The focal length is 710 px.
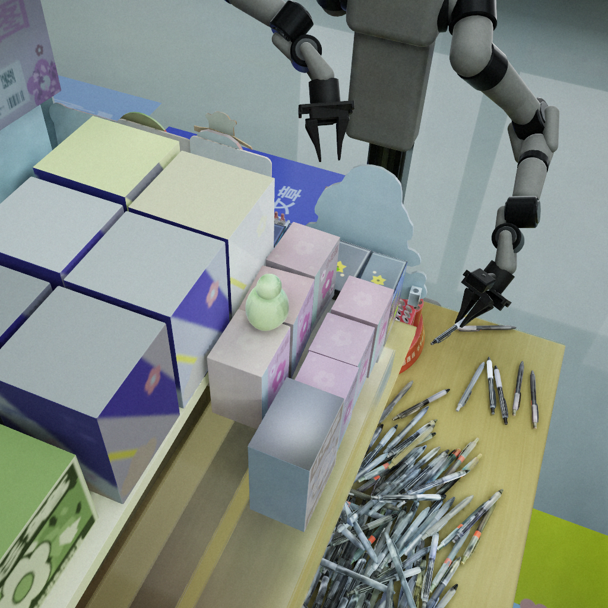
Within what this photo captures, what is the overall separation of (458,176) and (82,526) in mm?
2744

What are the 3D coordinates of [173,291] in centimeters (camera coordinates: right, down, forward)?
(-13.9, -1.3, 76.3)

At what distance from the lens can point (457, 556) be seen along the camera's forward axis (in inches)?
47.60

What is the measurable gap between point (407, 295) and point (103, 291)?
631mm

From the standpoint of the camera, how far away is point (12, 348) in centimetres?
70.3

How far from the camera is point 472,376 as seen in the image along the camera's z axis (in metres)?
1.46

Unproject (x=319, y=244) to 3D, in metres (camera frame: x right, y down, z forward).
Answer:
(0.022, -0.083, 0.997)

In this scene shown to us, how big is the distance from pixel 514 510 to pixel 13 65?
1112mm

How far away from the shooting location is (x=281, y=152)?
3263 mm

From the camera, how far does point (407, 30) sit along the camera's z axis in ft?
4.79

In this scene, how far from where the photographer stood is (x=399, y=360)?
1.18 metres

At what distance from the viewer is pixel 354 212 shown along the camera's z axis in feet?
3.81

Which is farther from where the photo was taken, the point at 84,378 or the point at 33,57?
the point at 33,57

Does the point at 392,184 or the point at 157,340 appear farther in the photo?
the point at 392,184

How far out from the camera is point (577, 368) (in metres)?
2.48

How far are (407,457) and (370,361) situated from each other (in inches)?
13.83

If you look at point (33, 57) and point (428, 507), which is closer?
point (33, 57)
